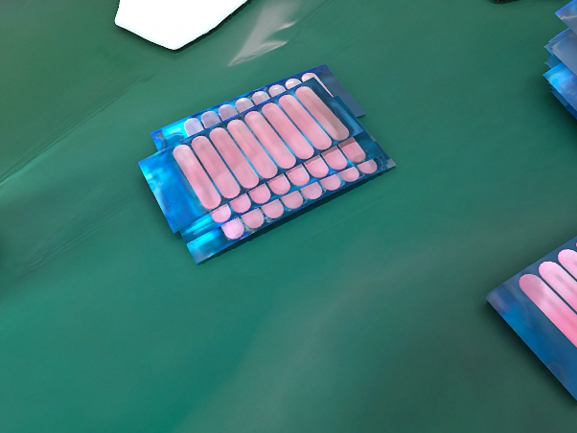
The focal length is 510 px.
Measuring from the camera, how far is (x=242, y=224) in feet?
0.900

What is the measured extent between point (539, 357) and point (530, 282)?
3.4 centimetres

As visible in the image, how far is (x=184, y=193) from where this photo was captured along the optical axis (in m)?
0.286

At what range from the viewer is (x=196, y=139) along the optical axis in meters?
0.304

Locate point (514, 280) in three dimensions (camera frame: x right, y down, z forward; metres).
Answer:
(0.103, 0.029, 0.235)

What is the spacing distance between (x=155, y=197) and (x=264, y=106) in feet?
0.283

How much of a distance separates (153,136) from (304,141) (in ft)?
0.326

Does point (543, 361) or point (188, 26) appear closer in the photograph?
point (543, 361)

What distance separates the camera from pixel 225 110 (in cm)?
32.9

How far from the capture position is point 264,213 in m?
0.277

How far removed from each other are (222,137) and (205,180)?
0.032 meters

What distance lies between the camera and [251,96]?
33.6 cm

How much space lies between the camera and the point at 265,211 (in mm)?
277

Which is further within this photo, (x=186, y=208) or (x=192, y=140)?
(x=192, y=140)

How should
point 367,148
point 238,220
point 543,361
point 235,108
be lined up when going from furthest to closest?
point 235,108 → point 367,148 → point 238,220 → point 543,361

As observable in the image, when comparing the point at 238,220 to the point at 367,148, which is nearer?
the point at 238,220

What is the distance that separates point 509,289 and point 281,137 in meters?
0.147

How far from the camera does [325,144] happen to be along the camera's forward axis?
29.3cm

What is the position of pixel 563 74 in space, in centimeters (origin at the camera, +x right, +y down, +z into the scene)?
(15.7, -8.2, 29.5)

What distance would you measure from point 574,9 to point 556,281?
0.162 meters

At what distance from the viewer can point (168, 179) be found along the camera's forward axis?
0.292 metres

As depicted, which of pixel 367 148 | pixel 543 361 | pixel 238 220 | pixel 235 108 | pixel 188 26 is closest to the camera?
pixel 543 361

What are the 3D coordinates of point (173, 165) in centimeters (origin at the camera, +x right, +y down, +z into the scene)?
(-6.6, -3.0, 29.7)
